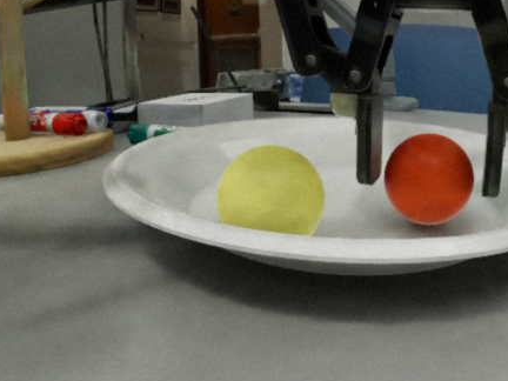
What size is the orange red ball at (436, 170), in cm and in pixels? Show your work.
Actual size ≈ 3.9 cm
Opposite edges: (396, 211), (460, 147)
Size in the image = sqrt((460 - 396)^2 + (211 - 147)^2) = 91 px
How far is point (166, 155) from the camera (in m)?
0.26
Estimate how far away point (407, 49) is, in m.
1.08
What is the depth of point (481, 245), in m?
0.13
